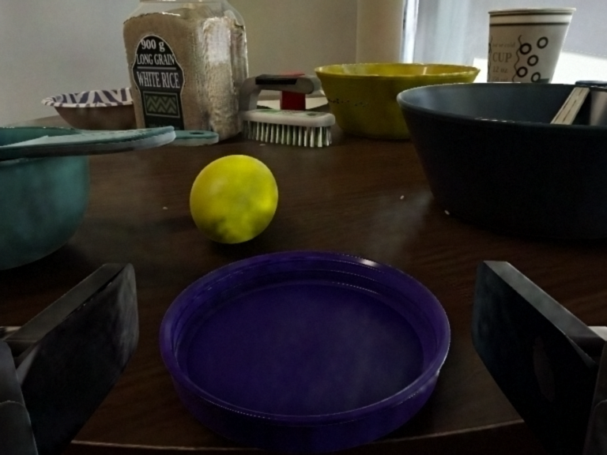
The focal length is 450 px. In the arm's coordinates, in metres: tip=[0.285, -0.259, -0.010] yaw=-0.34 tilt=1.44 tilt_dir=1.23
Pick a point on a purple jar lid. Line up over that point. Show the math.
Purple jar lid: at (339, 343)
Spot straight below the gripper: (307, 401)
Gap right in the picture: about 0.012 m
Gap up in the picture: about 0.027 m
Picture right, in the arm's axes = (cos(yaw), sin(yaw)) = (cos(-0.34), sin(-0.34)) = (0.943, -0.333)
Picture up, in the arm's axes = (-sin(yaw), cos(yaw)) = (0.333, 0.943)
Move = gap right * picture right + gap up * picture up = 0.012 * (0.943, -0.333) + 0.027 * (0.333, 0.943) = (0.020, 0.021) m
Goal = tip + move = (0.285, -0.259) + (0.020, 0.021) = (0.305, -0.238) m
Length of the move = sqrt(0.020^2 + 0.021^2) = 0.029 m
Lined up before the move (within 0.02 m)? 0.029 >= 0.02, so no
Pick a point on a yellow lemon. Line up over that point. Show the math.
Yellow lemon: at (228, 206)
Spot straight below the gripper: (307, 401)
Gap right in the picture: about -0.036 m
Gap up in the picture: about 0.095 m
Picture right, in the arm's axes = (cos(yaw), sin(yaw)) = (cos(-0.34), sin(-0.34)) = (0.943, -0.333)
Picture up, in the arm's axes = (-sin(yaw), cos(yaw)) = (0.333, 0.943)
Move = gap right * picture right + gap up * picture up = -0.036 * (0.943, -0.333) + 0.095 * (0.333, 0.943) = (-0.002, 0.102) m
Goal = tip + move = (0.285, -0.259) + (-0.002, 0.102) = (0.283, -0.157) m
Length of the move = sqrt((-0.002)^2 + 0.102^2) = 0.102 m
Lined up before the move (within 0.02 m)? 0.102 >= 0.02, so no
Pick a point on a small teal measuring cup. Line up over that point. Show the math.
Small teal measuring cup: at (22, 151)
Spot straight below the gripper: (307, 401)
Gap right in the picture: about -0.113 m
Gap up in the picture: about 0.078 m
Picture right, in the arm's axes = (cos(yaw), sin(yaw)) = (cos(-0.34), sin(-0.34)) = (0.943, -0.333)
Picture up, in the arm's axes = (-sin(yaw), cos(yaw)) = (0.333, 0.943)
Move = gap right * picture right + gap up * picture up = -0.113 * (0.943, -0.333) + 0.078 * (0.333, 0.943) = (-0.081, 0.111) m
Goal = tip + move = (0.285, -0.259) + (-0.081, 0.111) = (0.204, -0.148) m
Length of the move = sqrt((-0.081)^2 + 0.111^2) = 0.137 m
Lined up before the move (within 0.02 m)? 0.137 >= 0.02, so no
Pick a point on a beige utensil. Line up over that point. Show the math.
Beige utensil: at (572, 107)
Spot straight below the gripper: (307, 401)
Gap right in the picture: about 0.182 m
Gap up in the picture: about 0.210 m
Picture right, in the arm's axes = (cos(yaw), sin(yaw)) = (cos(-0.34), sin(-0.34)) = (0.943, -0.333)
Picture up, in the arm's axes = (-sin(yaw), cos(yaw)) = (0.333, 0.943)
Move = gap right * picture right + gap up * picture up = 0.182 * (0.943, -0.333) + 0.210 * (0.333, 0.943) = (0.242, 0.137) m
Goal = tip + move = (0.285, -0.259) + (0.242, 0.137) = (0.527, -0.122) m
Length of the move = sqrt(0.242^2 + 0.137^2) = 0.278 m
Lined up before the move (within 0.02 m)? 0.278 >= 0.02, so no
